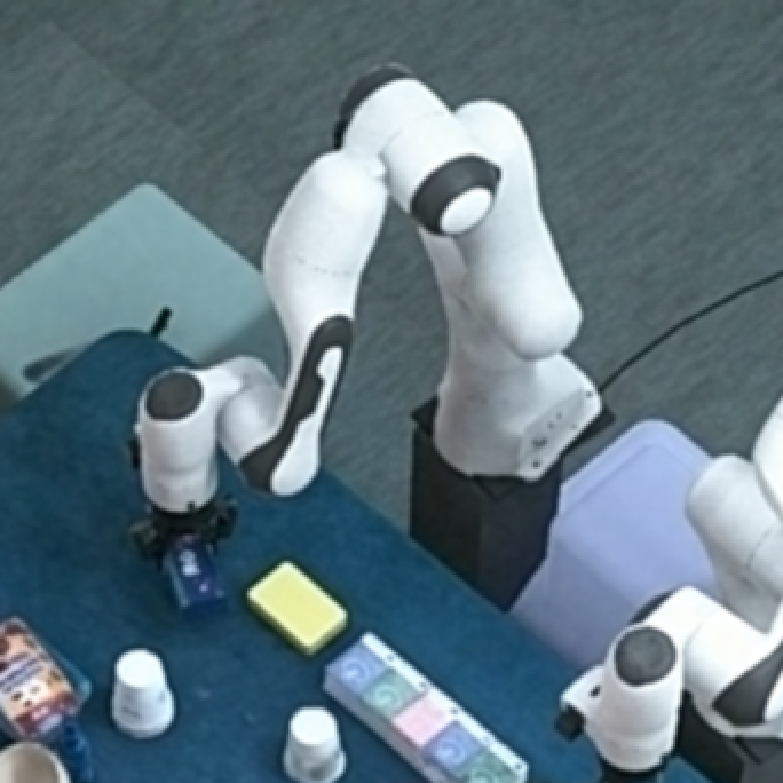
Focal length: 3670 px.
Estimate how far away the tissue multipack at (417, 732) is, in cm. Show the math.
True span ≈ 8.9 cm
Endpoints: (400, 753), (448, 698)
Span in pixels = sqrt((448 - 400)^2 + (753 - 698)^2) = 73 px
Depth = focal length * true span / span in pixels = 3670 * 8.9 / 73 = 447.4 cm
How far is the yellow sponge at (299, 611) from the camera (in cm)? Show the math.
True span ≈ 11.6 cm
Endpoints: (263, 579), (330, 638)
Span in pixels = sqrt((330 - 263)^2 + (638 - 579)^2) = 89 px
Depth = focal length * true span / span in pixels = 3670 * 11.6 / 89 = 478.3 cm
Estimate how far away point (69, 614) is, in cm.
458.2
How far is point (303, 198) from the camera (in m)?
4.11
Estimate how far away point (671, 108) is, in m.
5.99
